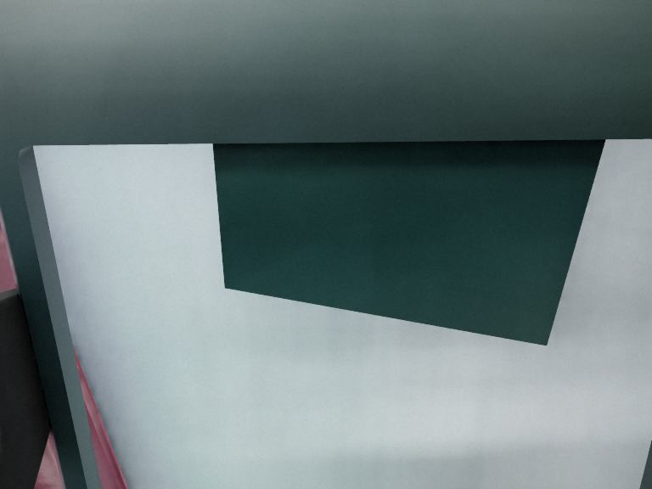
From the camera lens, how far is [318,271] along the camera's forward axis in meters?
0.076

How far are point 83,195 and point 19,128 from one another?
0.069 metres

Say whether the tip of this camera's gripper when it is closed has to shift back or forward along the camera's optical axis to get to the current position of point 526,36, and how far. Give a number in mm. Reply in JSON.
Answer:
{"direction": "back", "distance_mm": 21}

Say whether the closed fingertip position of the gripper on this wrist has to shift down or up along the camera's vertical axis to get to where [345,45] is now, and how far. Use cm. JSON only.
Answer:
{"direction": "up", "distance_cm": 2.8}

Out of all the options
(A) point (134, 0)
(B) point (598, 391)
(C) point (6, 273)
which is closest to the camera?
(A) point (134, 0)

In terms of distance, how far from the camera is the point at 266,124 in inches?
2.56

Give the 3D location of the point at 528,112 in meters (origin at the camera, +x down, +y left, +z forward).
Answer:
(-0.012, -0.018, 0.064)

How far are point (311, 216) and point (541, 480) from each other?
0.387 ft

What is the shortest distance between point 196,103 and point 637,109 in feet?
0.130

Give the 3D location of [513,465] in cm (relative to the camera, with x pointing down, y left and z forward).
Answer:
(5.0, -4.2, 16.2)

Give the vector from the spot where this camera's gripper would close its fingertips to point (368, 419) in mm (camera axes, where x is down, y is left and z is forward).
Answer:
(27, -4, 73)

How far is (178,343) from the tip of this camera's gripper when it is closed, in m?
0.074

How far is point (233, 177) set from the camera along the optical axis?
0.235 feet

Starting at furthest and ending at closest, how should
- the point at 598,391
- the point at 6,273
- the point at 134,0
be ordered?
the point at 598,391
the point at 6,273
the point at 134,0

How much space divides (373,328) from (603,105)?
0.088 m

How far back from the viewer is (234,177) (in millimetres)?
72

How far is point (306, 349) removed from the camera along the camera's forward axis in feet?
0.484

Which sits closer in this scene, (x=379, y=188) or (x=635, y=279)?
(x=379, y=188)

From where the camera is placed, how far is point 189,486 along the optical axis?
6.48 inches

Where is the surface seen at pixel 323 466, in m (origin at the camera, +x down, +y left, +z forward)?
(0.050, 0.000, 0.162)

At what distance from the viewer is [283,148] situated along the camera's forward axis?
7.0 centimetres

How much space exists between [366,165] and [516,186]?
0.050 feet

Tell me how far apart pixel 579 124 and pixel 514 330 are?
2.5 centimetres

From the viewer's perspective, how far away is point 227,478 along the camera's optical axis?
16.3 cm

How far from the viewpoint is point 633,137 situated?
0.066 meters

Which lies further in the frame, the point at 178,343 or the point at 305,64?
the point at 178,343

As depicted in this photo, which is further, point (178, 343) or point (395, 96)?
point (178, 343)
